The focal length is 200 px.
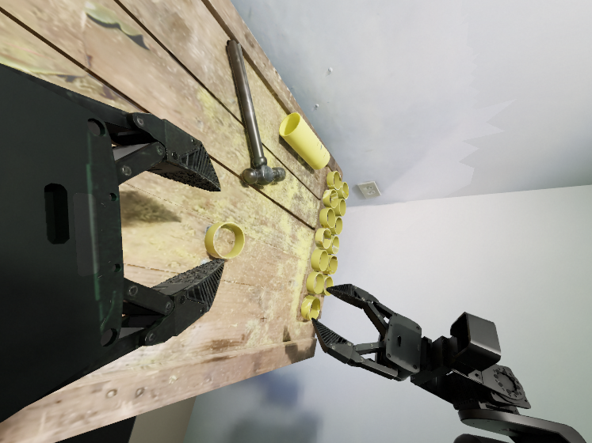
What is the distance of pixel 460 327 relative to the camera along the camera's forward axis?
262mm

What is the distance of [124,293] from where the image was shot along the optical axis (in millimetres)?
83

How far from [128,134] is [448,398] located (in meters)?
0.50

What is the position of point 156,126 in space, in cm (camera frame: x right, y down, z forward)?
(-7.5, -5.1, 10.5)

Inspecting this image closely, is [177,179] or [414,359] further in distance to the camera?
[414,359]

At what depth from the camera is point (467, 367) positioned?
242 millimetres

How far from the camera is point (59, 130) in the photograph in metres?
0.05

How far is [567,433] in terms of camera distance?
22.5cm

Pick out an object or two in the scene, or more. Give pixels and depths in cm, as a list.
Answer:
- ball peen hammer (261, 162): 31.7 cm
- yellow plastic pipe (289, 126): 40.2 cm
- yellow ring (208, 236): 25.7 cm

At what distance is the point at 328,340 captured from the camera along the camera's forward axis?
1.035 feet

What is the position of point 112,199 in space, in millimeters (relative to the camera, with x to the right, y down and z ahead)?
(-65, -8, 68)

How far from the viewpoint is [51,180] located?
0.169ft

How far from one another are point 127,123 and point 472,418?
1.489ft

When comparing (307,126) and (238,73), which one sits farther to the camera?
(307,126)

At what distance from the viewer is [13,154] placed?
0.148 ft

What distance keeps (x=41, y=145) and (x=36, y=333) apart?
1.85 inches

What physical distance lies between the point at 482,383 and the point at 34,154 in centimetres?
41.7

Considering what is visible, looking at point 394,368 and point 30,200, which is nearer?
point 30,200
